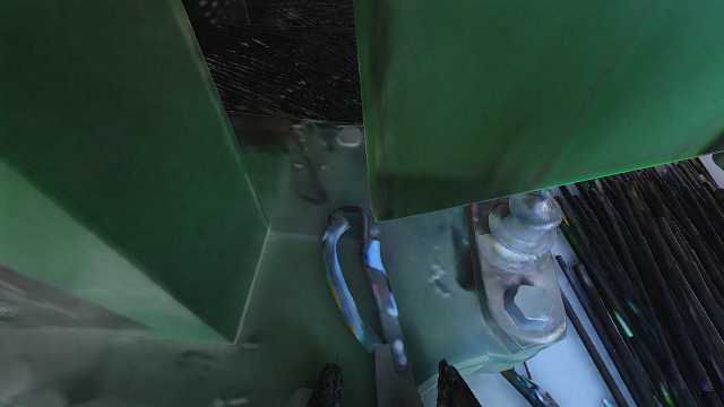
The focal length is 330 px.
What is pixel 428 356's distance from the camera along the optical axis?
0.399 ft

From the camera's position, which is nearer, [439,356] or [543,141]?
[543,141]

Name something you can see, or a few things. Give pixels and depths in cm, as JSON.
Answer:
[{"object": "thin black rod", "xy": [622, 245], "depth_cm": 15.7}]

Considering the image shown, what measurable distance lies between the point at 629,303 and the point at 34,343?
24.0cm

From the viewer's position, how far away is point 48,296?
0.093 metres

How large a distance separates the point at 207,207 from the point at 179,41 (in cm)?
4.2

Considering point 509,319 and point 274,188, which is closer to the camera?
point 509,319

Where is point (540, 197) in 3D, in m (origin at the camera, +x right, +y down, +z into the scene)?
(0.061, -0.002, 0.115)

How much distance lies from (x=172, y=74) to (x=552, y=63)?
7.7cm

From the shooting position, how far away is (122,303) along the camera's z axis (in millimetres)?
91

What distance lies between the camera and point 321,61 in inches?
9.06

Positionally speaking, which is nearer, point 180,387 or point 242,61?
point 180,387

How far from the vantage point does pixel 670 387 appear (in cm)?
13.0

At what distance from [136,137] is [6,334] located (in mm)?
124

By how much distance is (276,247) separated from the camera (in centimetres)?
14.8

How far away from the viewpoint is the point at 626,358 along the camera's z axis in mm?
138

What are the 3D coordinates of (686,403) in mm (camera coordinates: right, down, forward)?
(121, 74, 125)

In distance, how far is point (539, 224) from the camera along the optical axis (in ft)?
0.380
